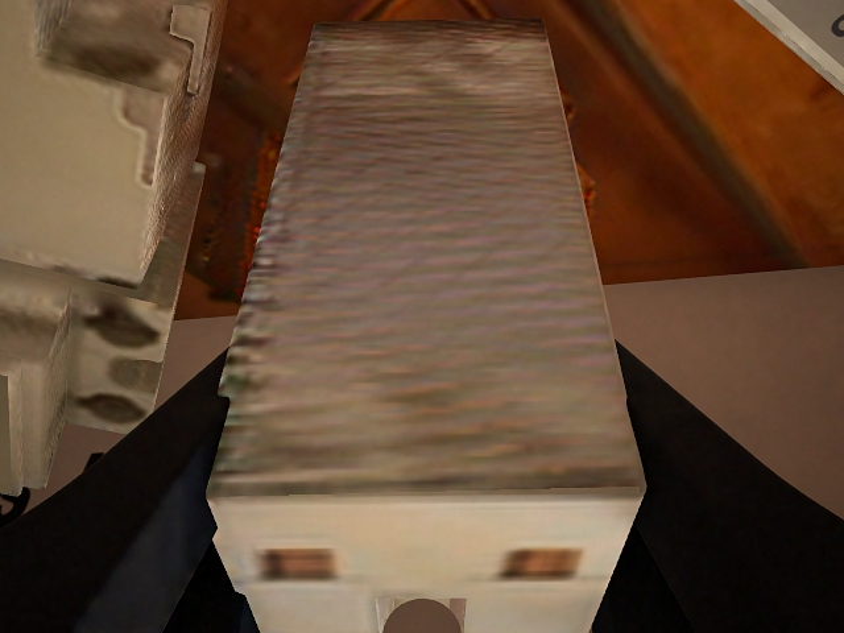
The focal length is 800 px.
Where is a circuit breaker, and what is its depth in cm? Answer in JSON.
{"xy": [397, 190], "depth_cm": 8.9}
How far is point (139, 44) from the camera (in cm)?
9.3
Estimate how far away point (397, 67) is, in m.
0.107
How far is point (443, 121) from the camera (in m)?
0.098
